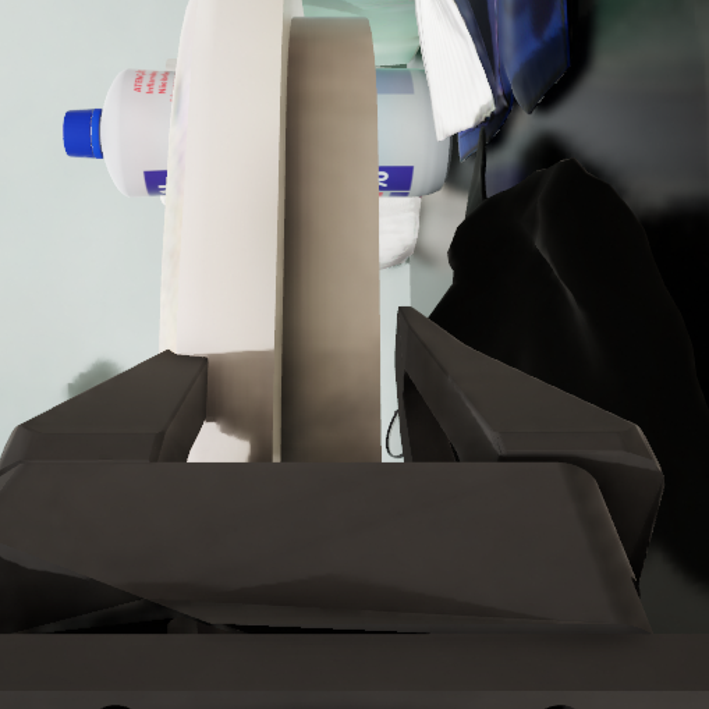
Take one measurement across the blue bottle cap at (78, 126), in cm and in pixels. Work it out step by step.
Actual size ≈ 3.0 cm
Endpoints: (78, 110), (79, 157)
Apparent size = √((79 - 78)² + (157 - 110)²) = 47 px
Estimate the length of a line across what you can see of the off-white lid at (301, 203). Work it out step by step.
Actual size ≈ 3.7 cm
Endpoints: (165, 203), (378, 203)
Apparent size = 378 - 165 = 213 px
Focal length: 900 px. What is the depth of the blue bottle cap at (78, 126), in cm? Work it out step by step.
Depth = focal length × actual size / apparent size = 900 × 3.0 / 47 = 57.4 cm
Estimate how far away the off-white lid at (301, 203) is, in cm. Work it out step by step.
Depth = focal length × actual size / apparent size = 900 × 3.7 / 213 = 15.6 cm
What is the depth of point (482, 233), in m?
0.303
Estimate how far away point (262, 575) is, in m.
0.093
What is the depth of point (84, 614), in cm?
9.7
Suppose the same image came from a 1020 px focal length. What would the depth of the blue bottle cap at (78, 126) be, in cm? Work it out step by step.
Depth = focal length × actual size / apparent size = 1020 × 3.0 / 47 = 65.1 cm
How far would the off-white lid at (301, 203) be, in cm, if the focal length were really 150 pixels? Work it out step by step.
Depth = focal length × actual size / apparent size = 150 × 3.7 / 213 = 2.6 cm
